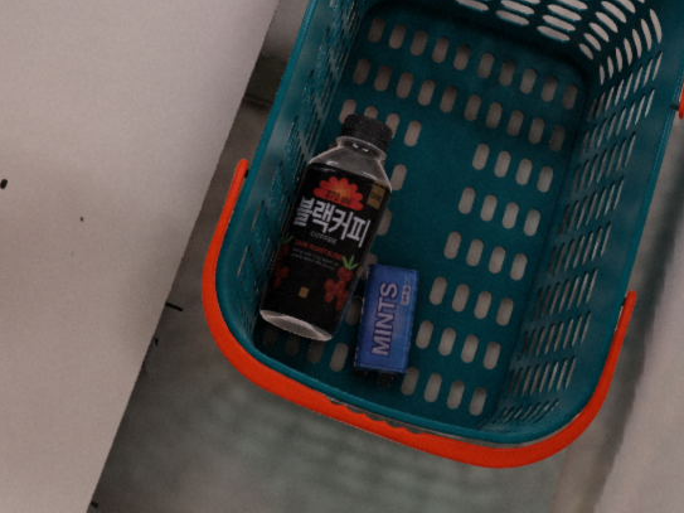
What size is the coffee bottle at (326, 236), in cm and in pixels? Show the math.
True span ≈ 15.1 cm
Opposite edges: (289, 331), (365, 141)
Span in pixels = √((365 - 289)² + (331 - 141)²) = 205 px
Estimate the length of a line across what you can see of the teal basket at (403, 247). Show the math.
True span ≈ 25.5 cm
Opposite edges: (276, 93), (646, 218)
Span in pixels = √((646 - 276)² + (218 - 93)²) = 391 px
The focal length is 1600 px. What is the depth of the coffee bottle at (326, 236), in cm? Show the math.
Depth = focal length · true span / span in pixels = 1600 · 15.1 / 205 = 117.9 cm
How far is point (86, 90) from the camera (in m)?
1.086
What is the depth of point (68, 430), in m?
1.025
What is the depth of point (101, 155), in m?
1.075
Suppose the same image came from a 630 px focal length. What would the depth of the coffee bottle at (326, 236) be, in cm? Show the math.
Depth = focal length · true span / span in pixels = 630 · 15.1 / 205 = 46.4 cm
